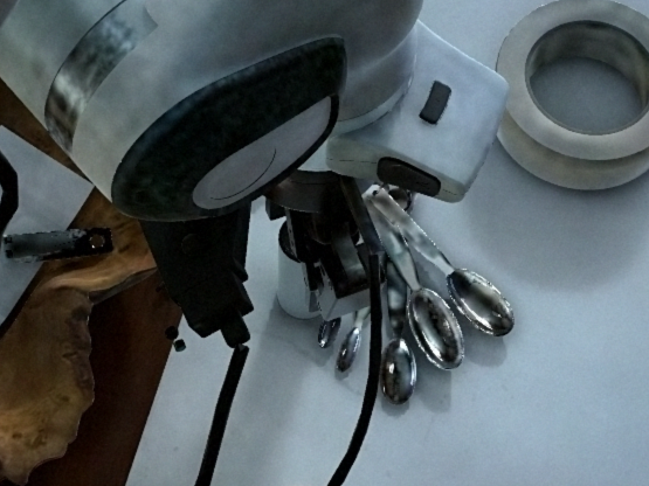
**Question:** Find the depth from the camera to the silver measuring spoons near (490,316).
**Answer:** 109.4 centimeters

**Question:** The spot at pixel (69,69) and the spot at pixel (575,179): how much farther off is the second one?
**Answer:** 39.3 centimeters

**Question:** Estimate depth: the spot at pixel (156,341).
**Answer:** 108.4 centimeters

